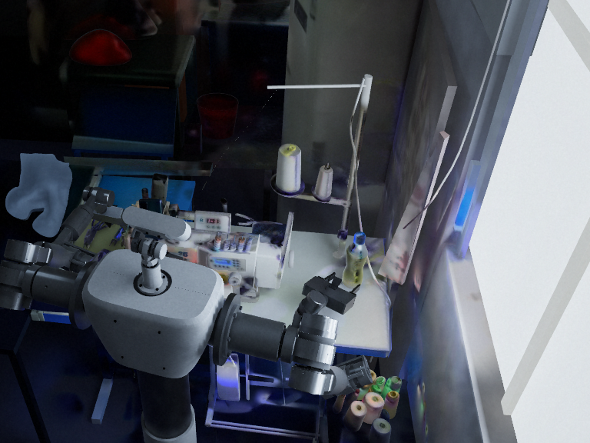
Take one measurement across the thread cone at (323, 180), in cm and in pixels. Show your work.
Actual span ≈ 12.2 cm
Endpoints: (322, 197), (325, 165)
Span in pixels = √((325 - 322)² + (197 - 165)²) = 32 px
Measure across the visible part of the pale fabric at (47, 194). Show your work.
Actual span ≈ 21.6 cm
Endpoints: (19, 185), (67, 201)
Span in pixels = √((67 - 19)² + (201 - 185)²) = 51 px
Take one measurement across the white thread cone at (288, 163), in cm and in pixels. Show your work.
Actual span ≈ 18.1 cm
Endpoints: (287, 192), (289, 143)
Span in pixels = √((289 - 287)² + (192 - 143)²) = 49 px
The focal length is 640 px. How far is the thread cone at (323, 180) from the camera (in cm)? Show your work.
Depth = focal length · actual span / span in pixels = 640 · 12.2 / 32 = 244.0 cm
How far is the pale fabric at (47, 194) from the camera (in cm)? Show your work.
Depth = focal length · actual span / span in pixels = 640 · 21.6 / 51 = 271.1 cm
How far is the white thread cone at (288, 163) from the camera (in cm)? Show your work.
Depth = focal length · actual span / span in pixels = 640 · 18.1 / 49 = 236.4 cm
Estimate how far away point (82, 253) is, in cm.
206.6
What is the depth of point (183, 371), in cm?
156.2
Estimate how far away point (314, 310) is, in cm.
204.2
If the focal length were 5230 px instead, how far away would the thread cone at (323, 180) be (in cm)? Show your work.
Depth = focal length · actual span / span in pixels = 5230 · 12.2 / 32 = 1993.9 cm
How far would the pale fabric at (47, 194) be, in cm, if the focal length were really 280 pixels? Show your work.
Depth = focal length · actual span / span in pixels = 280 · 21.6 / 51 = 118.6 cm
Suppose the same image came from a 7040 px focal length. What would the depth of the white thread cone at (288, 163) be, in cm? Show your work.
Depth = focal length · actual span / span in pixels = 7040 · 18.1 / 49 = 2600.5 cm
